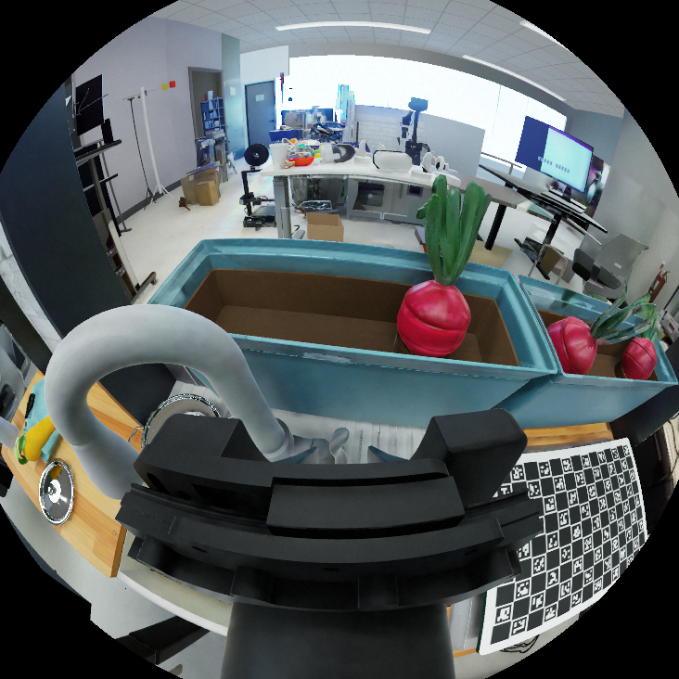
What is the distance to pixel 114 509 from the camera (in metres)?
0.161

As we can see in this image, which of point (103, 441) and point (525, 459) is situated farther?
point (525, 459)

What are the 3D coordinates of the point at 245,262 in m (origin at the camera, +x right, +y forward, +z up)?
(-0.076, 0.191, 0.062)

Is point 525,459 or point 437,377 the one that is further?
point 525,459

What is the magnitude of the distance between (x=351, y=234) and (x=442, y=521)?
6.341 ft

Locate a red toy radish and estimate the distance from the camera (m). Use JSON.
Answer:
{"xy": [440, 327], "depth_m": 0.145}

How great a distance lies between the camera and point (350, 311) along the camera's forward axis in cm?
21.1

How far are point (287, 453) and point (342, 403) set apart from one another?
5.6 centimetres

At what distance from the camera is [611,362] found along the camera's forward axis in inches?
7.52

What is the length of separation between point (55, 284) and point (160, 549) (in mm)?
207

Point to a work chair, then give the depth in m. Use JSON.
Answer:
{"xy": [608, 257], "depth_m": 0.751}

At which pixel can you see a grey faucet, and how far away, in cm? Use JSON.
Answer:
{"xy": [104, 339], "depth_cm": 5.3}

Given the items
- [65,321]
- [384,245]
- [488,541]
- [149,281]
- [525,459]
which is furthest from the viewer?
[384,245]

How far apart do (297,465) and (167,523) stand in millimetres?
28

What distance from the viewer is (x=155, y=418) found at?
0.221m

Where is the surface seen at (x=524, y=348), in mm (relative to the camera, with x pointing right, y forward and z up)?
(123, 140, -6)

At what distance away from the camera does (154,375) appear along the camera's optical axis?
0.238 metres

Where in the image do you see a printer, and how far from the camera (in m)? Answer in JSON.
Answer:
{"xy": [275, 224], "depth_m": 1.823}

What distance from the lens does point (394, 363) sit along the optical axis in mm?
127

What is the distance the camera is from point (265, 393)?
0.627 ft

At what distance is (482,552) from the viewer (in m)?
0.026
